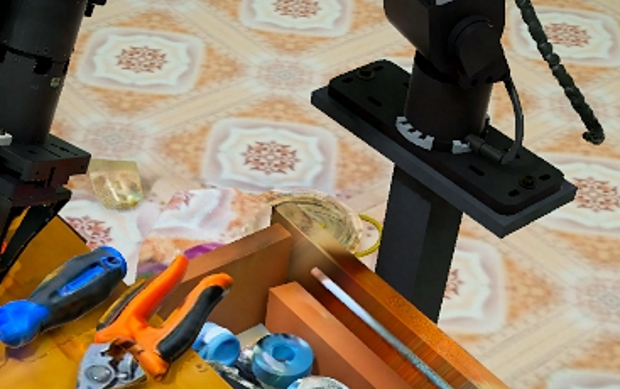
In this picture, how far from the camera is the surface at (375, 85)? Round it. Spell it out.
One hundred five centimetres.
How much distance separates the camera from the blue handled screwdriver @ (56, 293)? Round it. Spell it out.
Seventy-nine centimetres.
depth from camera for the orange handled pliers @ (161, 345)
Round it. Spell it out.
Seventy-nine centimetres.
